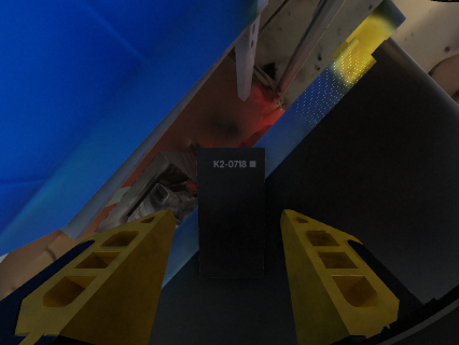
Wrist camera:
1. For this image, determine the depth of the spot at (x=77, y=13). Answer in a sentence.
The distance from the camera to the spot at (x=77, y=13) is 11.4 cm.
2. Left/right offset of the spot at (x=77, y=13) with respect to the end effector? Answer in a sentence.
The lateral shift required before the jaws line up with the spot at (x=77, y=13) is 10.1 cm to the left.
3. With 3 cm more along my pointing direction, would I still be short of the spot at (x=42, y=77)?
Yep.
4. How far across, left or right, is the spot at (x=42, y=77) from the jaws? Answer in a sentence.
The sideways correction needed to align the end effector with the spot at (x=42, y=77) is 13.7 cm to the left.
